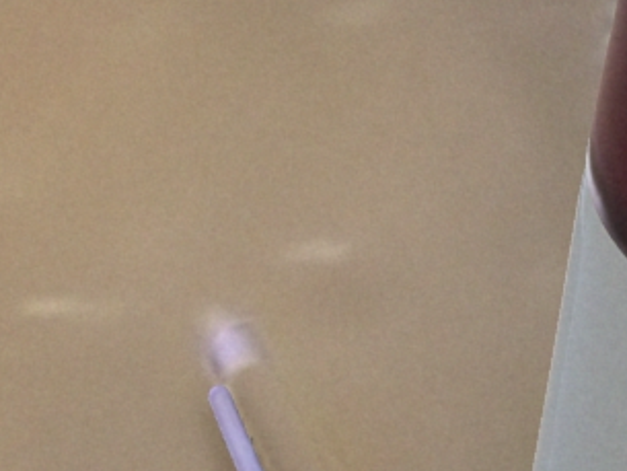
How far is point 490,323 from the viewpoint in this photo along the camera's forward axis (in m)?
0.44

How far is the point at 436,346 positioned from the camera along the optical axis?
430 mm

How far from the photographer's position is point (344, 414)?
41.2cm

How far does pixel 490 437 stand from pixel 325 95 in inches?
6.01

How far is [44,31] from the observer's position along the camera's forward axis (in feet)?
1.77

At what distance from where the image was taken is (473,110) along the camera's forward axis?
50.8 cm

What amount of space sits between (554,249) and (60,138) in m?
0.16

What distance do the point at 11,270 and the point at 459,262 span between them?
0.13m

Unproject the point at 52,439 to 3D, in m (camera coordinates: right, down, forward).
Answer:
(-0.069, 0.054, 0.404)

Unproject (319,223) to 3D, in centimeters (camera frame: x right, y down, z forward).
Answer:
(0.2, -0.4, 46.7)

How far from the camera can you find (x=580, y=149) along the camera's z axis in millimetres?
494

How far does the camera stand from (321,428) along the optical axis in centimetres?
40.8

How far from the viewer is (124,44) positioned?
0.53 meters

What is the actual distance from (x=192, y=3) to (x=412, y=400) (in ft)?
0.66

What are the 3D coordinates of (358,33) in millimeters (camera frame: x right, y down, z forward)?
(16, -71, 539)

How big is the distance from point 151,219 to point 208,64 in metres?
0.08

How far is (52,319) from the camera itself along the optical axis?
43.6 cm

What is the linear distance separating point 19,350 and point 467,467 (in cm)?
12.9
